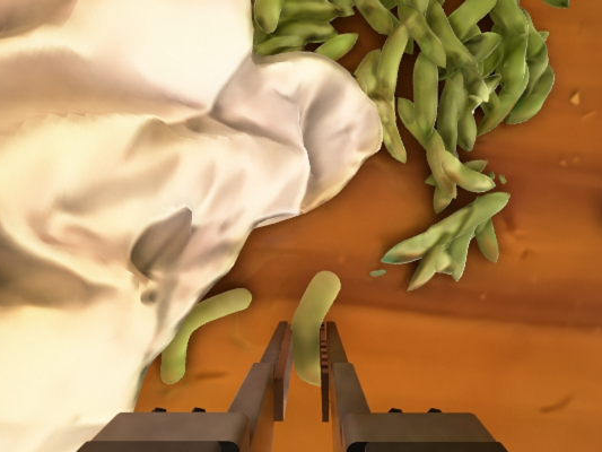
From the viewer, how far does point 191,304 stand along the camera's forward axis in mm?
123

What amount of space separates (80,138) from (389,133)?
0.411ft

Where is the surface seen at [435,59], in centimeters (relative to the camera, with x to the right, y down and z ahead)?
(6.8, -8.3, 11.4)

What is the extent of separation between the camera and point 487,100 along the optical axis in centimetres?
12.0

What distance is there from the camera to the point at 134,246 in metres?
0.105

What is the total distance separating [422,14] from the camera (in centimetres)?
11.6

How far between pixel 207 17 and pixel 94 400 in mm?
164

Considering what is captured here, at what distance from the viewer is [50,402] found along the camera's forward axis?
0.315 feet

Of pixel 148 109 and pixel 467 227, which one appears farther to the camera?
pixel 467 227

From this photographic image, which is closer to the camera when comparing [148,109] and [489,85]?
[148,109]

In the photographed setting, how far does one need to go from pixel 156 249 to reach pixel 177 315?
0.037 m

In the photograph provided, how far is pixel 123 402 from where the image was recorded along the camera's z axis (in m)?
0.122

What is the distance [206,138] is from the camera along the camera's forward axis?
3.31 inches

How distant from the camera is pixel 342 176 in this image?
5.01 inches

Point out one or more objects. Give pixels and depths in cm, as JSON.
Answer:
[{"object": "green bean pod", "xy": [303, 329], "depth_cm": 10.3}]

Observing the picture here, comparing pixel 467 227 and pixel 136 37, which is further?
pixel 467 227

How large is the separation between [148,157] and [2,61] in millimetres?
34

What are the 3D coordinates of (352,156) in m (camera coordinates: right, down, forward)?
(0.030, -0.038, 0.129)
